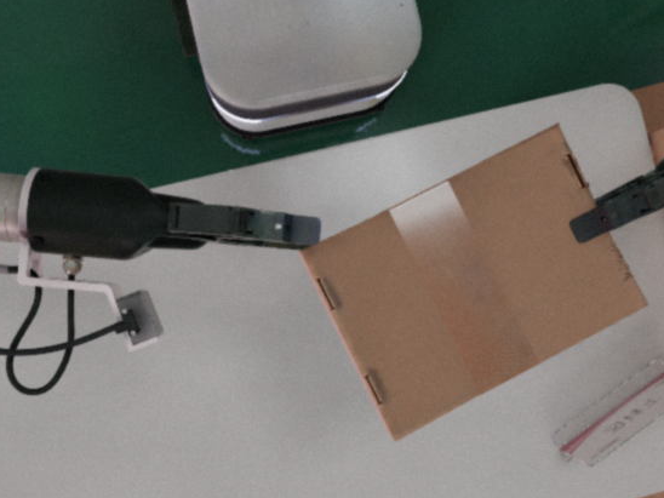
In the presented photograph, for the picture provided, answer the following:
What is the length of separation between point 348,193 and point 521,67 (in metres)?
0.88

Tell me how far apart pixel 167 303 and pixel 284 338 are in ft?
0.56

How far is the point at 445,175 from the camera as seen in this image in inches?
43.02

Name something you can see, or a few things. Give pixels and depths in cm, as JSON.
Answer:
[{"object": "sign holder", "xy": [610, 430], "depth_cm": 103.9}, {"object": "small cardboard box", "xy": [520, 267], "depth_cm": 63.8}]

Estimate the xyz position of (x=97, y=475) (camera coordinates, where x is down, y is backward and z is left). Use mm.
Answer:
(312, -1031, 323)

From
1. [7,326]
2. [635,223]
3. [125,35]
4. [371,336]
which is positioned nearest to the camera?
[371,336]

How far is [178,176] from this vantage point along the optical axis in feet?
5.54

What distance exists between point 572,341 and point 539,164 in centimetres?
15.2

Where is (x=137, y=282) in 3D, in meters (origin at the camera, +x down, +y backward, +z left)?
(0.047, -1.046, 0.271)

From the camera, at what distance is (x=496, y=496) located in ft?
3.55

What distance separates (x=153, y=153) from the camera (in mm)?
1684

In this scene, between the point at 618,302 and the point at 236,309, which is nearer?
the point at 618,302

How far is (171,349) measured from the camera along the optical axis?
3.435 feet

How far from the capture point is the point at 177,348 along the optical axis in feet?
3.44

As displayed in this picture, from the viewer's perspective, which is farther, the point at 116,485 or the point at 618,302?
the point at 116,485

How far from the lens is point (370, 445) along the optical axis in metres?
1.07

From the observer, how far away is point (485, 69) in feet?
5.78

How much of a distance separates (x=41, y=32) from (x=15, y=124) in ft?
0.70
